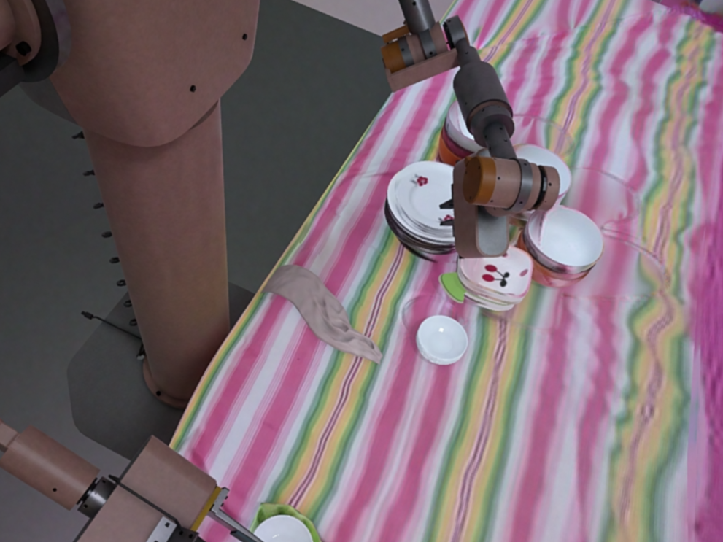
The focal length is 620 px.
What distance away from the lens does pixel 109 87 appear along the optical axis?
59.3 cm

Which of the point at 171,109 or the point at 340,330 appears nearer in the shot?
the point at 171,109

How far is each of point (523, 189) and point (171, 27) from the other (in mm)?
391

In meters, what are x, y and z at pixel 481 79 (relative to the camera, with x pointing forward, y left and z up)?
(0.790, -0.152, 0.242)

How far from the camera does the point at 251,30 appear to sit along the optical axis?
0.749m

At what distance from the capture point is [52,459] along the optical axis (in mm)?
572

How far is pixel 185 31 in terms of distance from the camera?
0.609 meters

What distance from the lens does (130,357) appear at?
4.652 ft

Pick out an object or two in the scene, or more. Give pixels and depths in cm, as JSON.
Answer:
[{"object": "small white dish", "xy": [433, 339], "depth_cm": 97.2}, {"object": "crumpled cloth", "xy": [286, 285], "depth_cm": 99.6}]

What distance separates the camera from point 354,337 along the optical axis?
0.956m

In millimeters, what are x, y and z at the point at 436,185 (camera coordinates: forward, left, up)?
(1111, -134, 152)

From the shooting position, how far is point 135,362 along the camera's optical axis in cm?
141.2

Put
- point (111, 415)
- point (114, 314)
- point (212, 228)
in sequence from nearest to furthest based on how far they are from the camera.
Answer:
1. point (212, 228)
2. point (111, 415)
3. point (114, 314)

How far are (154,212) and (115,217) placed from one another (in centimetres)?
7.7

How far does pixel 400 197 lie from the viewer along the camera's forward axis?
106.6 centimetres

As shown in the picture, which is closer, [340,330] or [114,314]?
[340,330]

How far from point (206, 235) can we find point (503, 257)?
48.0cm

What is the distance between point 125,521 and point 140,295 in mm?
524
